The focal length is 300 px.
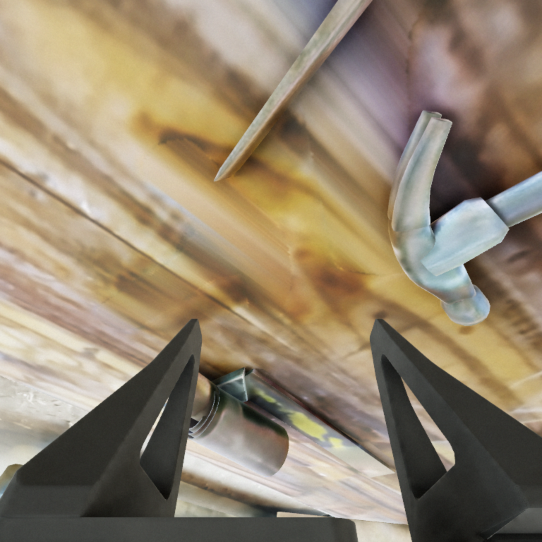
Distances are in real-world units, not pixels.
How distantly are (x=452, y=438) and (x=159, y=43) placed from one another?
0.192 meters

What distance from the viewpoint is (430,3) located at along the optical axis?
12.3cm

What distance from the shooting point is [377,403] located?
31.8 cm

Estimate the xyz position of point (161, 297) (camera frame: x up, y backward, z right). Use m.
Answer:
(-0.022, -0.254, -0.093)

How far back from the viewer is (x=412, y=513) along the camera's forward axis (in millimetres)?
103

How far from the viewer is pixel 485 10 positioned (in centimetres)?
12.2

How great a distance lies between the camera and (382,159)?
0.534ft

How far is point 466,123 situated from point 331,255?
0.101 m

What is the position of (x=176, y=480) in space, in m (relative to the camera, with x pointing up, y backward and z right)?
(-0.075, -0.108, -0.034)

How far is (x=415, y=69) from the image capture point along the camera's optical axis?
137mm

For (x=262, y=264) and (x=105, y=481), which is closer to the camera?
(x=105, y=481)

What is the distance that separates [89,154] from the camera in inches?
7.13

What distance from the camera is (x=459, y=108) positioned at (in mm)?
144

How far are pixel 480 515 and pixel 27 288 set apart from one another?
0.334m

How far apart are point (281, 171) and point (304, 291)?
3.71 inches

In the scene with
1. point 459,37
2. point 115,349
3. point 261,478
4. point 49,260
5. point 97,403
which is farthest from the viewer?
point 261,478

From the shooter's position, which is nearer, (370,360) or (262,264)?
(262,264)
